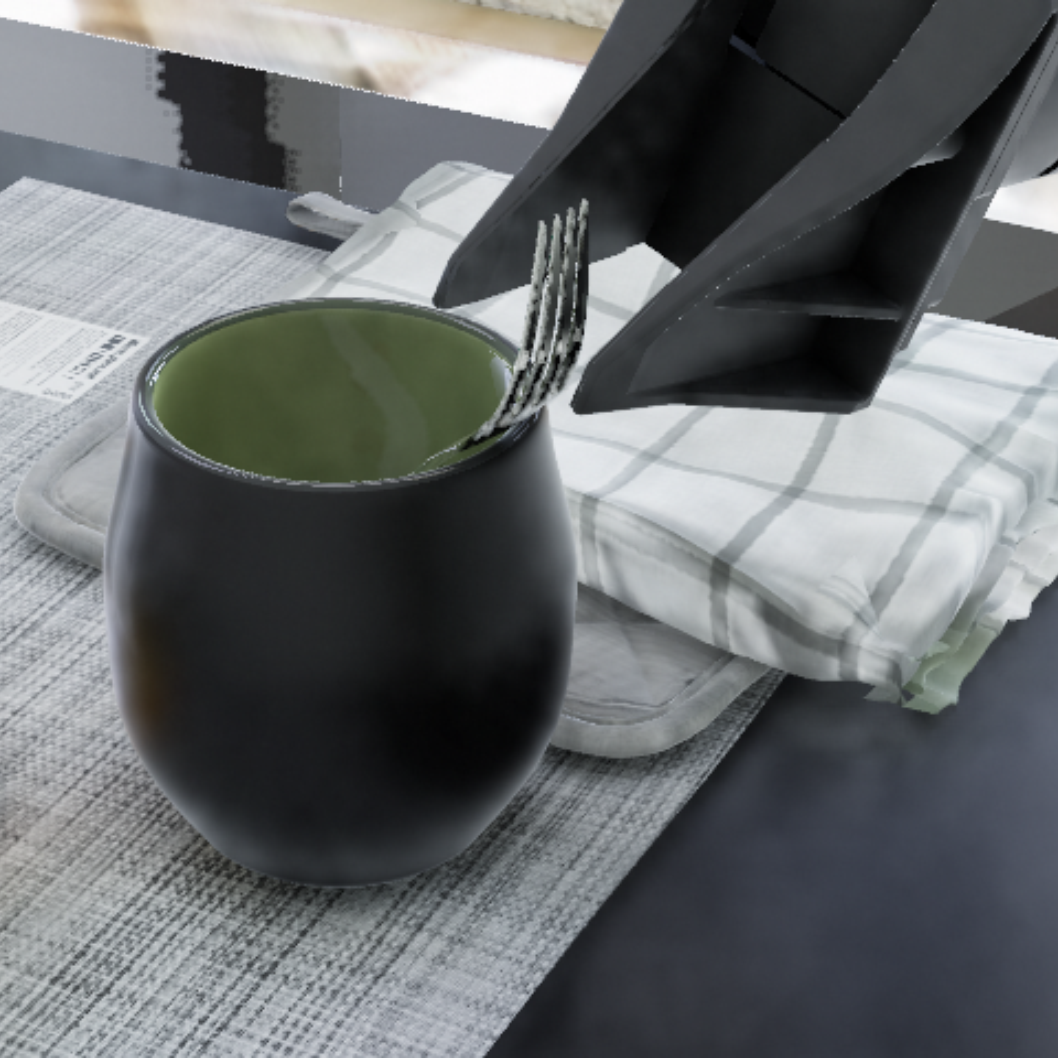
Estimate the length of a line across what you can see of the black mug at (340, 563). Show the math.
Physical size ≈ 13.2 cm
Edge pixels: (340, 298), (340, 888)
Size in the image = 888 - 298 = 590 px
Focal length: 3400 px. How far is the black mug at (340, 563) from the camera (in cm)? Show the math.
Distance from the camera = focal length × physical size / size in the image = 3400 × 13.2 / 590 = 76.1 cm
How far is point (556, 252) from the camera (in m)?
0.66
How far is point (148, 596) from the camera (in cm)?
71.8
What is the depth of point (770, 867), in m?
0.77
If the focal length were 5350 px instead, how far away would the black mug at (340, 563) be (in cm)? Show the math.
Distance from the camera = focal length × physical size / size in the image = 5350 × 13.2 / 590 = 119.7 cm
